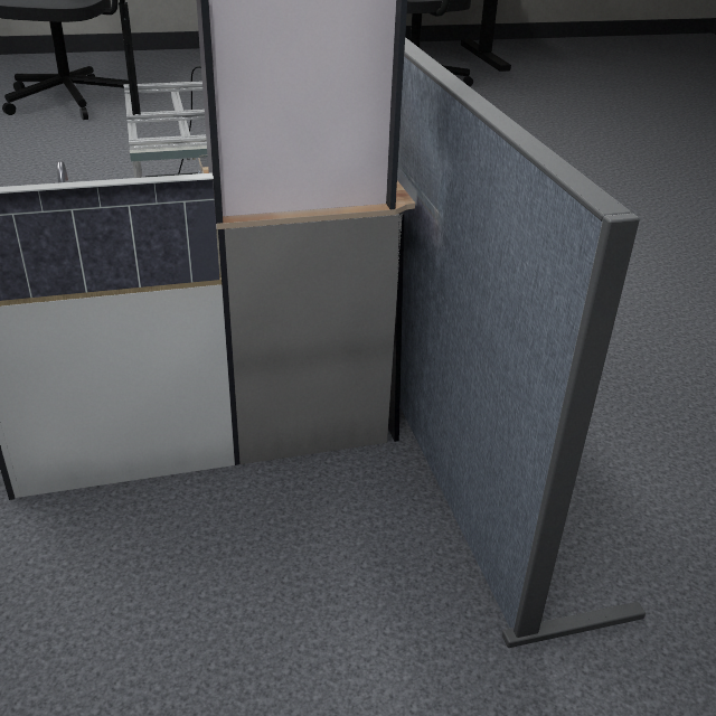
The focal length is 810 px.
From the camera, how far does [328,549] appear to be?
5.401ft

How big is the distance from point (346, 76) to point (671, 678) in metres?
1.213

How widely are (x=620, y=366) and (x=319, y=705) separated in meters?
1.303

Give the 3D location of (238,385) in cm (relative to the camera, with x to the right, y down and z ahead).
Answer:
(-25.4, 5.9, 172.8)

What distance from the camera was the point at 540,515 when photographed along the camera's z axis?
1.301 m

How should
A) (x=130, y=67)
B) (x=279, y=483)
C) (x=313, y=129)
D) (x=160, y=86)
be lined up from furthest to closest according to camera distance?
(x=160, y=86) → (x=130, y=67) → (x=279, y=483) → (x=313, y=129)

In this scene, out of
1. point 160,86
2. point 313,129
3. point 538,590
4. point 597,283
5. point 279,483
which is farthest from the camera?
point 160,86

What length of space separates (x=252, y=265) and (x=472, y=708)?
89.5 cm

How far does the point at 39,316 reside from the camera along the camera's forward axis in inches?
59.94

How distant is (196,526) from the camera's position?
1688 millimetres

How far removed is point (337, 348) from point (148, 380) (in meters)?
0.400

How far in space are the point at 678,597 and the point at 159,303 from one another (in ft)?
3.805

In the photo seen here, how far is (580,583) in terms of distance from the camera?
1.595 meters

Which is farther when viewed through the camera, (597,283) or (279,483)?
(279,483)

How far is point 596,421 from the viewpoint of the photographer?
202.6cm

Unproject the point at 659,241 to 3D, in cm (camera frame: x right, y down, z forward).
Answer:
(108.4, -42.0, 290.8)

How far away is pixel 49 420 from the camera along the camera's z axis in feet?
5.428

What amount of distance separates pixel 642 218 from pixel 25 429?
7.728ft

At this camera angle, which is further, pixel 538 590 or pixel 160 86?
pixel 160 86

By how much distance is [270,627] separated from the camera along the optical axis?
1487 mm

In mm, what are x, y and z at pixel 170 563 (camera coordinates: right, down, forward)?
(-372, 407, 1604)

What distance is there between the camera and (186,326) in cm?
161.5

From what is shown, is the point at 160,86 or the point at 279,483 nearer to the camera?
the point at 279,483
